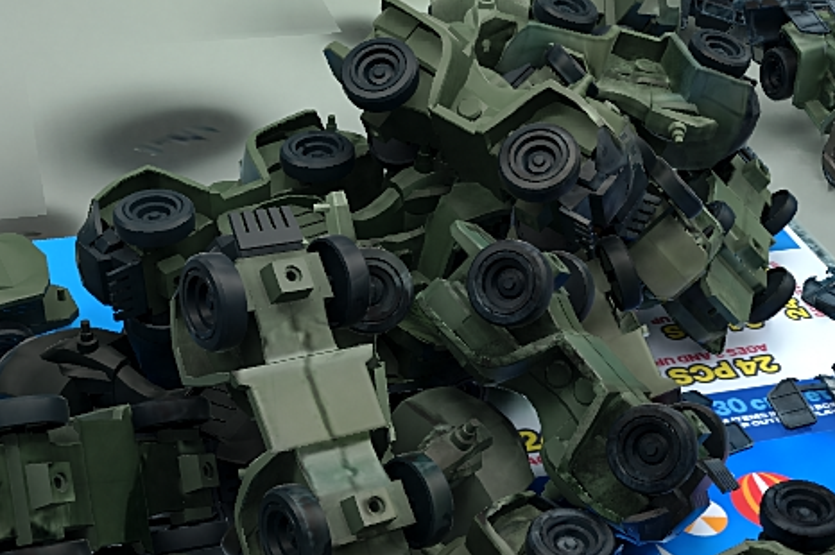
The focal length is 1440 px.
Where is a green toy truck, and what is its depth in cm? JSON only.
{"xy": [585, 392], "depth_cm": 73.8}
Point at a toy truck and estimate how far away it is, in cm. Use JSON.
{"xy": [119, 468], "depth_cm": 70.0}
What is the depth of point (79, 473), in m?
0.68
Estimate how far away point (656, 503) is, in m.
0.72
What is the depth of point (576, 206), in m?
0.78
